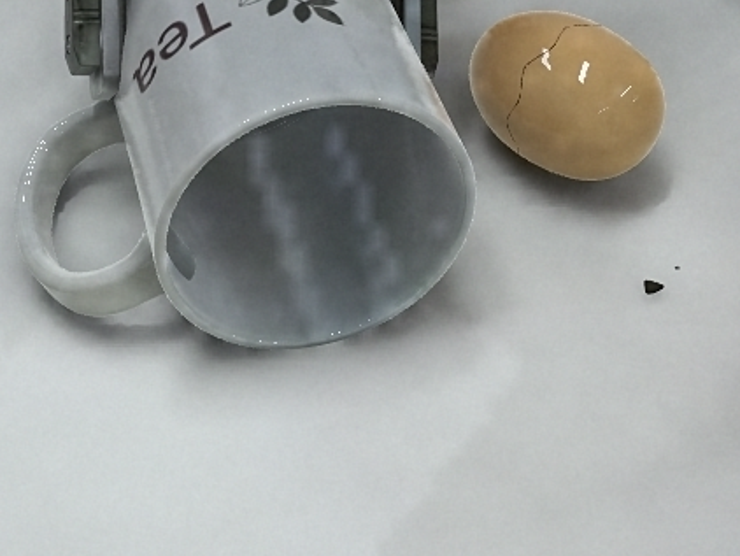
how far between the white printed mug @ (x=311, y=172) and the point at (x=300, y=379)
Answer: It comes to 7.6 cm.
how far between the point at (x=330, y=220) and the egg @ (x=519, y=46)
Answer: It comes to 7.4 cm.
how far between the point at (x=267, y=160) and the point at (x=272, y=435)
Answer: It comes to 10.4 cm.
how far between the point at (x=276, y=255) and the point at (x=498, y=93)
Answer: It comes to 8.1 cm.
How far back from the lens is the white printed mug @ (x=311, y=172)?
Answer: Around 41.9 cm.
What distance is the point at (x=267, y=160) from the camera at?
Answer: Estimated at 42.7 cm.
